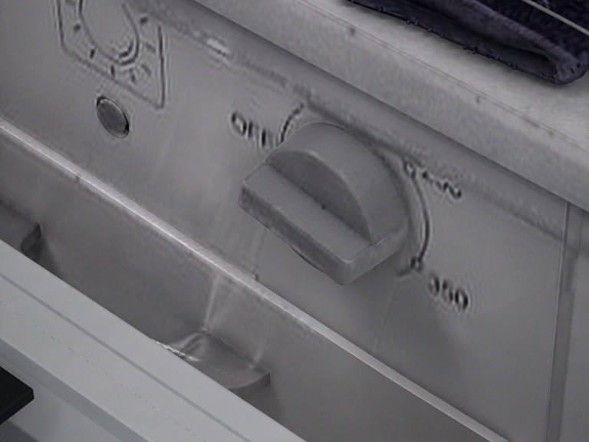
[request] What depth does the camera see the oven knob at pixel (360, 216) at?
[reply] Roughly 21.2 in.
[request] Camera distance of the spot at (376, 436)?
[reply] It's roughly 23.9 in from the lens.
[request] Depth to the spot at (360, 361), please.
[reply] The spot at (360, 361) sits about 23.3 in away.
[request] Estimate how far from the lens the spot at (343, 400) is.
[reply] Around 24.0 in.
